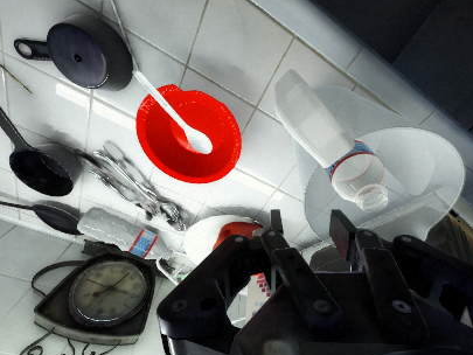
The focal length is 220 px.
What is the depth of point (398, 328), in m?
0.063
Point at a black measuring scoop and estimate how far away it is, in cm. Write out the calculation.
Pixel: (106, 63)
Edges: (65, 75), (94, 16)
Size in pixels = √((94 − 65)² + (75 − 16)²) = 66 px
Physical size ≈ 8.2 cm
Distance from the camera = focal length × physical size / size in pixels = 220 × 8.2 / 66 = 27.3 cm
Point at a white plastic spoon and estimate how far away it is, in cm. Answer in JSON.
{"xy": [196, 143], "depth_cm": 36.1}
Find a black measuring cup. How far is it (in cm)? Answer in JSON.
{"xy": [49, 168], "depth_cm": 40.1}
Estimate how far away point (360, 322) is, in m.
0.071
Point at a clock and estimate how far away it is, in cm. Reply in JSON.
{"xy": [99, 294], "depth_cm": 42.1}
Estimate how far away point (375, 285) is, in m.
0.080
